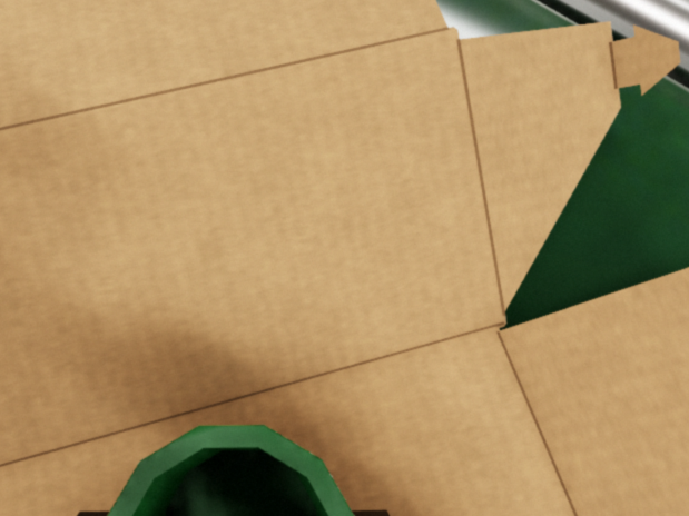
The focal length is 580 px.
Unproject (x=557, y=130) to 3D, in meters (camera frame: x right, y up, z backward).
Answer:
(0.064, 0.040, -0.187)

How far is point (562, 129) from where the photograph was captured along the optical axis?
18.8 centimetres

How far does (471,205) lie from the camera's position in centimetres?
18.9

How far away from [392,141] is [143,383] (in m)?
0.10

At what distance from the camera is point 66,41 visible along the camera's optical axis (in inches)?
6.18

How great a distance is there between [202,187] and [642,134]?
171 mm

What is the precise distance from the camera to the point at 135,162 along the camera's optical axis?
159 mm

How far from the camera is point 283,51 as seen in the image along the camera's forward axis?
16.6cm

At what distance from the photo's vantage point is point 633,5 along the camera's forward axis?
261 millimetres

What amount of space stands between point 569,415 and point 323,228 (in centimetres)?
9.2

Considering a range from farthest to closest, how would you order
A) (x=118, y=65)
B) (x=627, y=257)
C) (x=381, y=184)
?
(x=627, y=257) > (x=381, y=184) > (x=118, y=65)

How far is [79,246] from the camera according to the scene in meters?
0.16

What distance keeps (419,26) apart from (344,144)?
0.137 feet

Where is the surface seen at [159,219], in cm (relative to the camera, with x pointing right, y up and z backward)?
(-5.4, 1.1, -16.4)

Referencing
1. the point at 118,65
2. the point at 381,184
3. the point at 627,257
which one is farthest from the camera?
the point at 627,257

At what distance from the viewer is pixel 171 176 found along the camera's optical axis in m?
0.16

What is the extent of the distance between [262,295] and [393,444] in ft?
0.20

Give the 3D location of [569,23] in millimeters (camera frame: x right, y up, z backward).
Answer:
(93, 99, -252)

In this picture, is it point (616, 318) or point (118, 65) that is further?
point (616, 318)

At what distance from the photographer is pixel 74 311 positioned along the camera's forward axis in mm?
163

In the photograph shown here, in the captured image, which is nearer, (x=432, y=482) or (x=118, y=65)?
(x=118, y=65)

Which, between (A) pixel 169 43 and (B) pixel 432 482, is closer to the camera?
(A) pixel 169 43

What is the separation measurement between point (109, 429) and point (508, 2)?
0.23 metres
